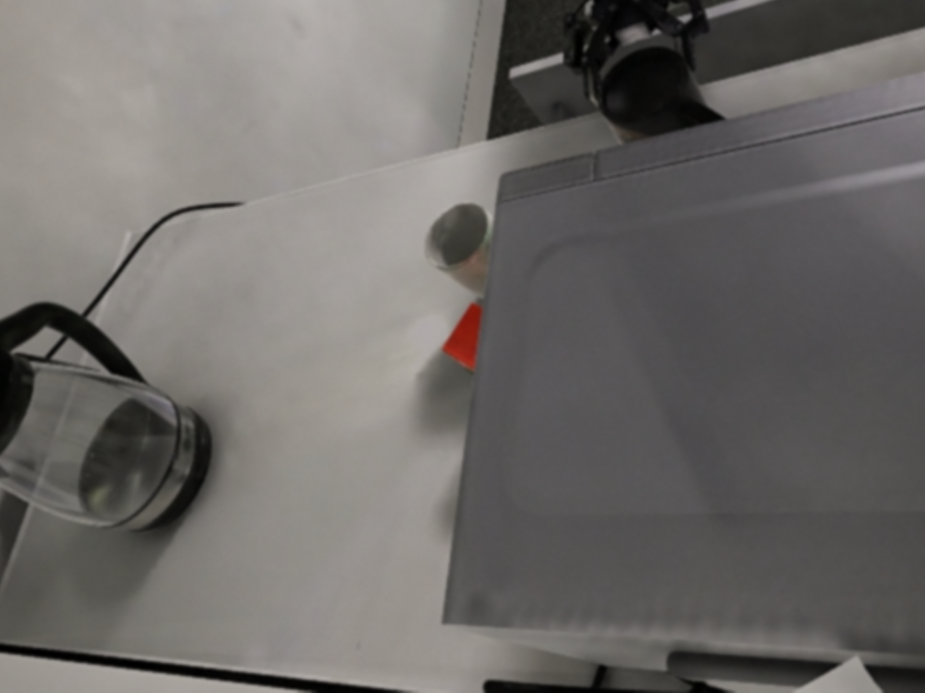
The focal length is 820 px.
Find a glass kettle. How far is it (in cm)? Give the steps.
Pixel: (52, 413)
Edge pixels: (39, 507), (105, 335)
Span in pixels = √((105 - 39)² + (507 - 335)²) = 184 px
True span ≈ 19.4 cm
Distance = focal length × true span / span in pixels = 820 × 19.4 / 184 = 86.5 cm
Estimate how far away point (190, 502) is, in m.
0.916
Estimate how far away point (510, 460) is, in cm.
44.3
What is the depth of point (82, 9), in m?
1.230
